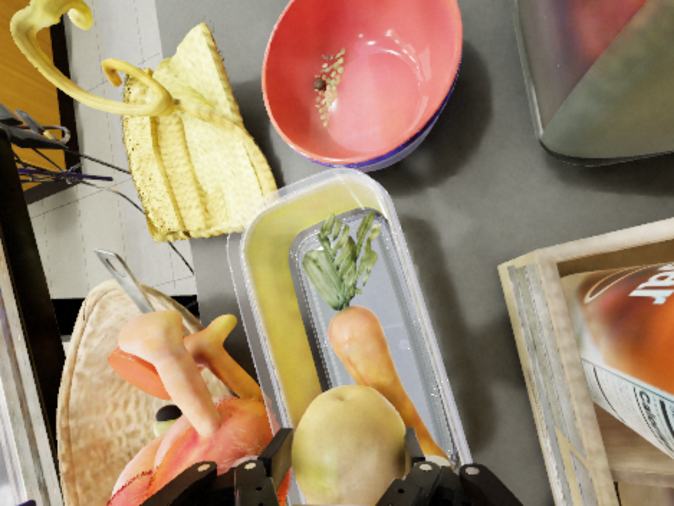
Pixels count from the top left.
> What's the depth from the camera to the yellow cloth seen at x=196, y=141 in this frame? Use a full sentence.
In camera coordinates, the yellow cloth seen at x=196, y=141 has a depth of 288 mm.
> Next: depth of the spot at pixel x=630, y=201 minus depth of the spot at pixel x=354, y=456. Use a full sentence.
Compared with the spot at pixel x=354, y=456, the spot at pixel x=630, y=201 is farther from the lens by 45 mm.
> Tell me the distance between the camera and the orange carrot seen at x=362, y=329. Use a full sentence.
The camera sees the orange carrot seen at x=362, y=329 at a depth of 180 mm.
